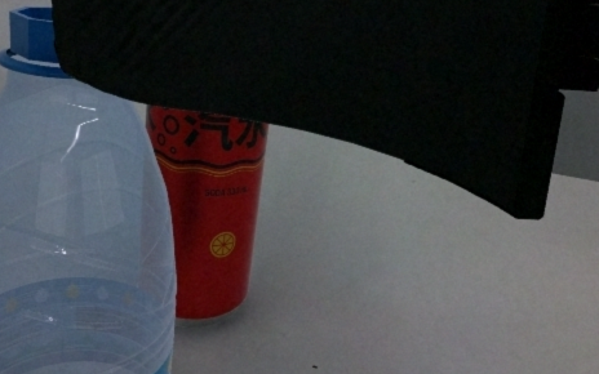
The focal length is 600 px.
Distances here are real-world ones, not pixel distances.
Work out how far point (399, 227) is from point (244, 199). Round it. about 0.19 m
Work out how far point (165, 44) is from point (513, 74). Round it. about 0.05 m
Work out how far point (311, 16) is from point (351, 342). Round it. about 0.25 m
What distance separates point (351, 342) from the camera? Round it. about 0.30 m
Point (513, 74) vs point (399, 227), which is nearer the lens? point (513, 74)
